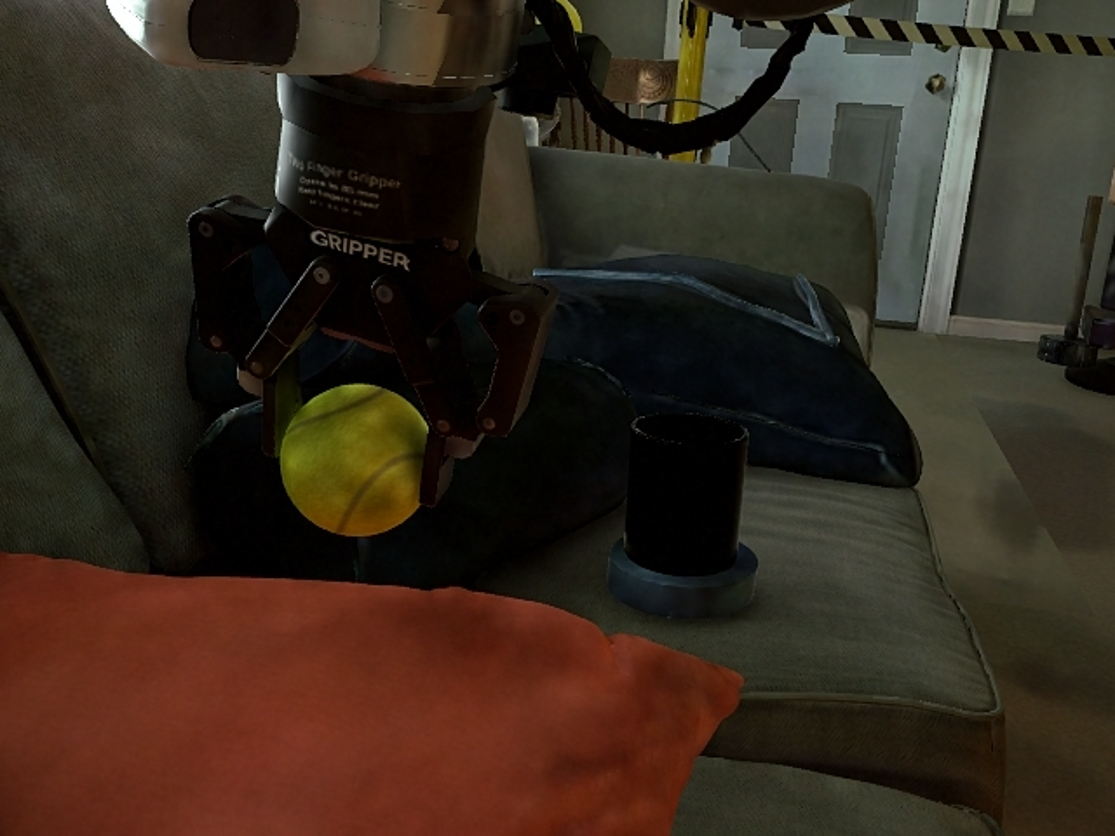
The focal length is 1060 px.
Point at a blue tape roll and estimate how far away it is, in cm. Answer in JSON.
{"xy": [636, 593], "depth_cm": 73.6}
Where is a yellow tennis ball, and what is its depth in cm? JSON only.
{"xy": [333, 483], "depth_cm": 42.2}
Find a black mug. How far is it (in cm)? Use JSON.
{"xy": [702, 481], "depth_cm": 71.5}
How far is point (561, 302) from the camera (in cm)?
110.4
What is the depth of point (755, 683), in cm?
65.7
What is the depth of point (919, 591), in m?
0.834
